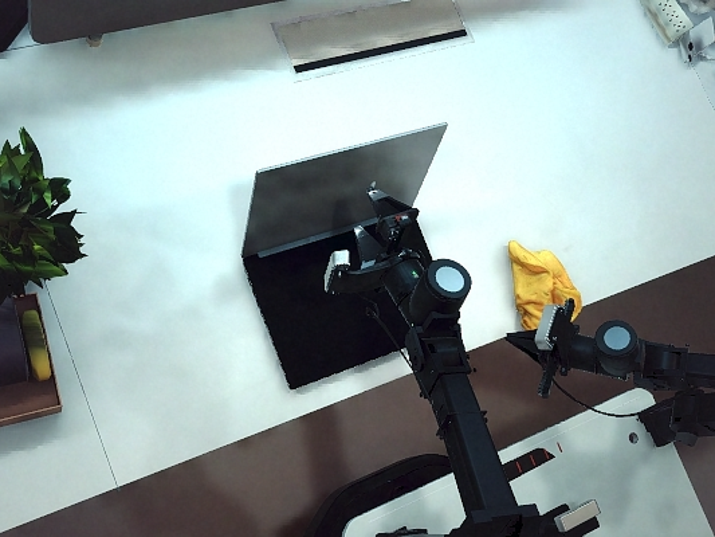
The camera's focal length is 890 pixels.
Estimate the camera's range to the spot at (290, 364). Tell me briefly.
Somewhere near 4.6 feet.
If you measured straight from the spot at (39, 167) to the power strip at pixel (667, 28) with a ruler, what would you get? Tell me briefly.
Just about 4.4 feet.
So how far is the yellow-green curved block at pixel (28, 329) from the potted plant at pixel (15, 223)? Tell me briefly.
Approximately 0.6 feet.
